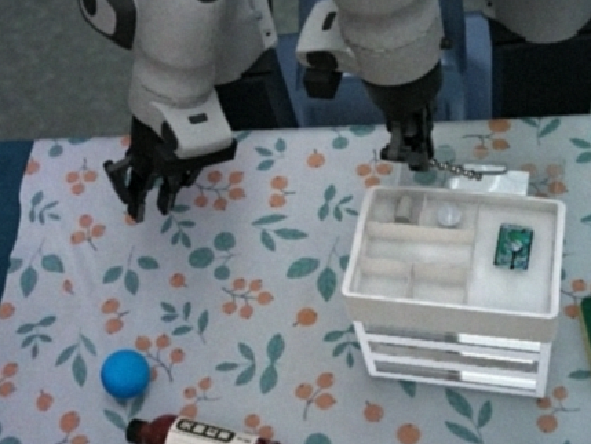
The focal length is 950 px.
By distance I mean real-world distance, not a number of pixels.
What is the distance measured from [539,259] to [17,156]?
83.7cm

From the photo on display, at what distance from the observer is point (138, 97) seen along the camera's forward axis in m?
1.002

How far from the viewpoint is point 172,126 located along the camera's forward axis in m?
0.982

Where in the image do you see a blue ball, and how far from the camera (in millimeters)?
(131, 382), 1184 millimeters

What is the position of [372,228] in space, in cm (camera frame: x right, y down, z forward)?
(8.5, 0.7, 104.3)

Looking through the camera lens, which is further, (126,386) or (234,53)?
(234,53)

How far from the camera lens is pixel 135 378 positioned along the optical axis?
3.890 ft

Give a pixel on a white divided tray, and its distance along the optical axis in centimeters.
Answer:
(374, 268), 102.3 centimeters

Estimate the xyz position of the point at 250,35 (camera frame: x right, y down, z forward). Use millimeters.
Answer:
(-68, -281, 1423)

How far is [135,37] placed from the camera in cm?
97.0

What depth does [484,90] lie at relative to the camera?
188.9 centimetres

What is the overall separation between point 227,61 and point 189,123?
458 mm

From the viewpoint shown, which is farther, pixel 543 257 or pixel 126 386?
pixel 126 386

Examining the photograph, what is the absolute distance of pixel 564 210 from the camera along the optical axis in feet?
3.290

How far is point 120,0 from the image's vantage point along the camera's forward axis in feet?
3.115

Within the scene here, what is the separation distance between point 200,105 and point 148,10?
12.0 cm

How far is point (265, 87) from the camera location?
57.60 inches

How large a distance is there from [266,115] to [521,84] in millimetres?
402

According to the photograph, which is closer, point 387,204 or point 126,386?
point 387,204
